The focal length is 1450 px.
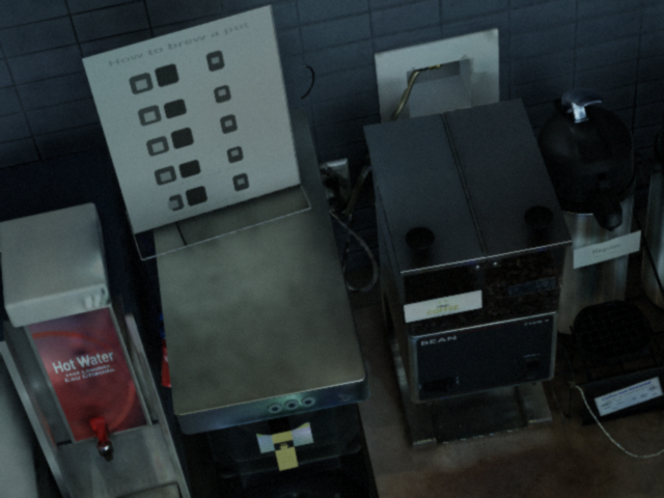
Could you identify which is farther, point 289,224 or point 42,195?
point 42,195

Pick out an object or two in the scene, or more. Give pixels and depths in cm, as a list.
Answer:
- black rack (640, 386): 207.8 cm
- instruction sign (241, 168): 178.5 cm
- thin grey cable (347, 249): 223.0 cm
- coffee machine (488, 221): 185.2 cm

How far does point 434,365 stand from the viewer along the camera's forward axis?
6.496 feet

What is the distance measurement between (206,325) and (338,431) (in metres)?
0.42

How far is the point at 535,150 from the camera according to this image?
192.2 centimetres

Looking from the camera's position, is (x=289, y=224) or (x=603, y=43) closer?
(x=289, y=224)

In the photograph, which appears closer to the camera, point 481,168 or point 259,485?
point 481,168

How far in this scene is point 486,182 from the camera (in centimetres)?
189.5

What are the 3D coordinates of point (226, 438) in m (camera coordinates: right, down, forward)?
(-0.147, 0.264, 2.026)

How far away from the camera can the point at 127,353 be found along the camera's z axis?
73.55 inches

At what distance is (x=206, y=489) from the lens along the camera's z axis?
212.9cm

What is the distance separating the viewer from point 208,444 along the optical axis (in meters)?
2.18

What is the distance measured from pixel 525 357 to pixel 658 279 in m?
0.27

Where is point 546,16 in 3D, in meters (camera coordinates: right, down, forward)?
(0.303, -0.329, 2.055)

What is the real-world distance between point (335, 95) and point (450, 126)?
0.20 m

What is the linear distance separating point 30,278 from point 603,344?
0.83 m

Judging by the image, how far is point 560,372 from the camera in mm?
2181

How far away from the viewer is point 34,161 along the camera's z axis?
6.777 feet
